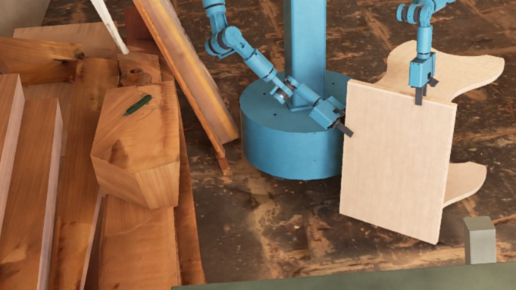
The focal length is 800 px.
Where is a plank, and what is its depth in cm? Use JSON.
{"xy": [42, 142], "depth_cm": 264.0}
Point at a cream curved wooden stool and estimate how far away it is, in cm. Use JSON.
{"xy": [408, 137], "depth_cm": 281.8}
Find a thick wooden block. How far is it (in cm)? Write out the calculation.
Position in the image: (130, 162)
Endpoints: (91, 147), (179, 144)
Size in the image = sqrt((179 - 91)**2 + (147 - 144)**2) = 88 px
True size ~ 27.5 cm
Distance = focal length * true size / size in the image = 800 * 27.5 / 88 = 250.0 cm
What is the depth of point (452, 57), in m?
3.118
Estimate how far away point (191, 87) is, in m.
3.463
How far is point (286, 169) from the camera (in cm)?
325.9
